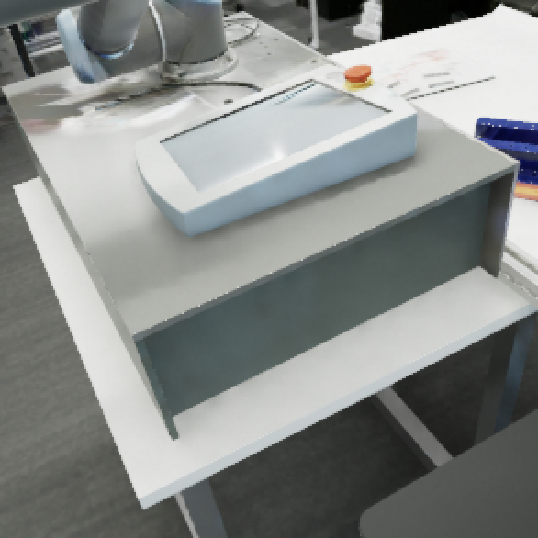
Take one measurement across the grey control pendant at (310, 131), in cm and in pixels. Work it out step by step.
Physical size ~ 35.2 cm
Edges: (147, 191), (402, 98)
Size in pixels = sqrt((402 - 147)**2 + (191 - 98)**2) = 271 px
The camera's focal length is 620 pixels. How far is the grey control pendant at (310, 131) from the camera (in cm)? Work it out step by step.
Depth = focal length * physical size / size in pixels = 620 * 35.2 / 271 = 80.5 cm
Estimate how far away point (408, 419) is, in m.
1.705
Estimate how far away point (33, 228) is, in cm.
116.5
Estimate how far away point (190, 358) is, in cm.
74.4
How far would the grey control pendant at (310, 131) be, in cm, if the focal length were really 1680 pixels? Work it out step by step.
Depth = focal length * physical size / size in pixels = 1680 * 35.2 / 271 = 218.2 cm
